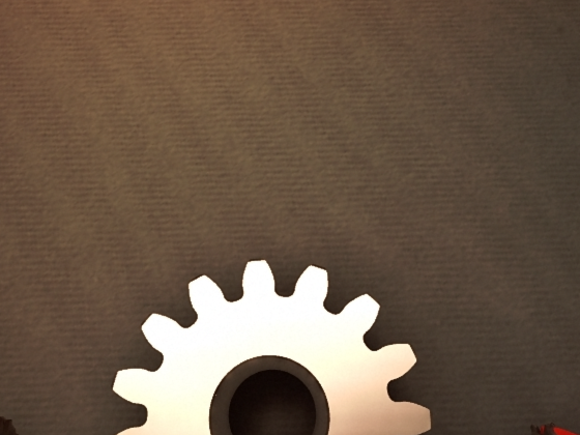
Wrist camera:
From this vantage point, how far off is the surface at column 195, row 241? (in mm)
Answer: 108 mm.
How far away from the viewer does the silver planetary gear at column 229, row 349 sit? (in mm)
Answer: 77 mm.
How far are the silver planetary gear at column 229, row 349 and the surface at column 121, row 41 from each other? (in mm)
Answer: 75 mm.
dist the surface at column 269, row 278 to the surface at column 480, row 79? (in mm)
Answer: 68 mm.
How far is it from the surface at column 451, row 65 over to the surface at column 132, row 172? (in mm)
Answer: 68 mm.
